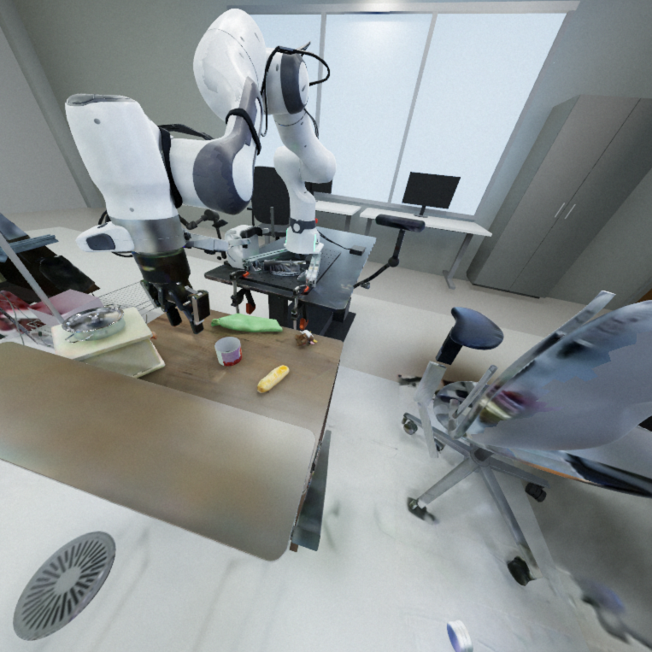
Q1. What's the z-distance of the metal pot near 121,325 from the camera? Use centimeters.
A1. Approx. 49.2 centimetres.

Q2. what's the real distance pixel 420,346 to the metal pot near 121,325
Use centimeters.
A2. Approx. 195.4 centimetres.

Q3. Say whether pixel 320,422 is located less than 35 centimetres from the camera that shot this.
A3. No.

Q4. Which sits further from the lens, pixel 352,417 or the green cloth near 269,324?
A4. Pixel 352,417.

